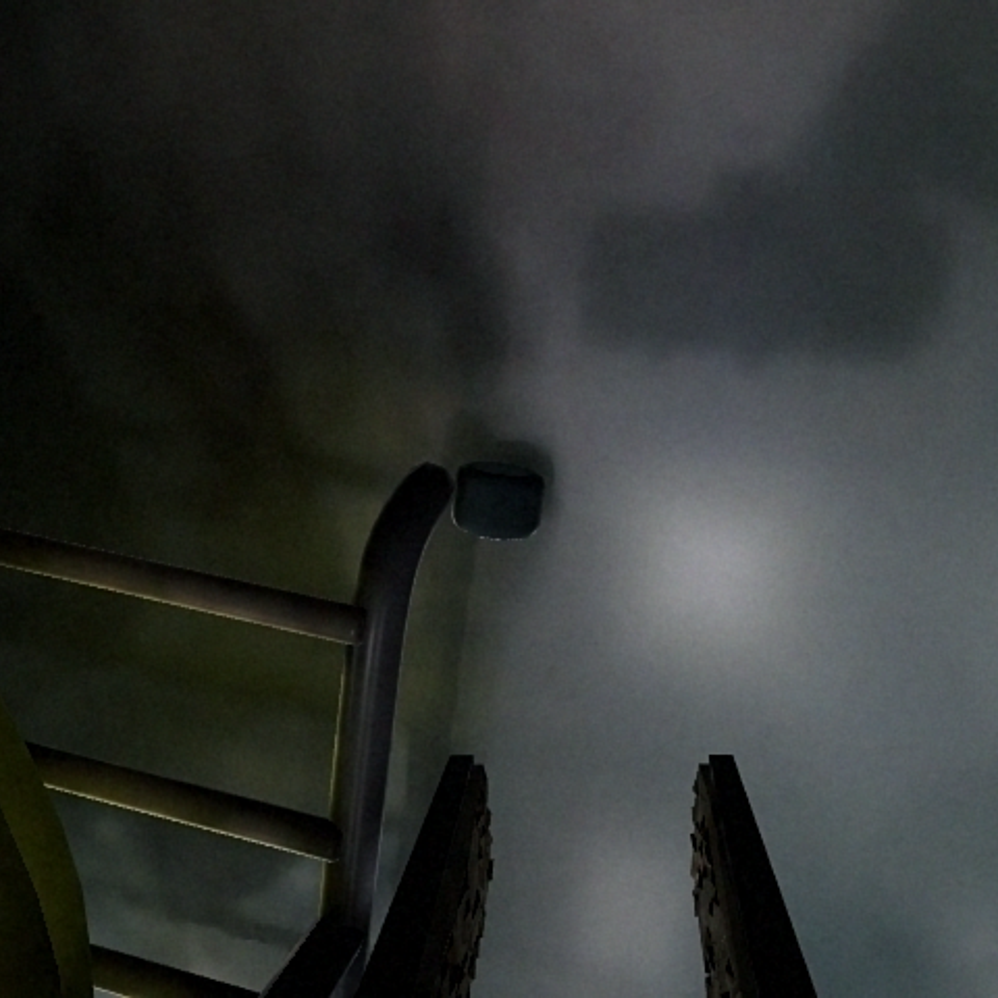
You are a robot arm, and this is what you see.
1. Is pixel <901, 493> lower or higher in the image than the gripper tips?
Higher
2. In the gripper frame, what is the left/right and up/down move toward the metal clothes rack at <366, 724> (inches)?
Left by 3.8 in and down by 3.6 in
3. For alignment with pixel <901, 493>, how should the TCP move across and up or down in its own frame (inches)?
Right by 5.8 in and down by 0.7 in
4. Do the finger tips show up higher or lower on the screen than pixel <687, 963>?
Higher
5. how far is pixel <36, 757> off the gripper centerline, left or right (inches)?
Left by 9.9 in
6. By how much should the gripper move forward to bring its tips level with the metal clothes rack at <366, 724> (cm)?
16.4 cm
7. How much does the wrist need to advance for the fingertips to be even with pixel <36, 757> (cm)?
18.1 cm
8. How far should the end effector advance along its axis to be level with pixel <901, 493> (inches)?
9.9 in
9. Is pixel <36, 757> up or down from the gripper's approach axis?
Down
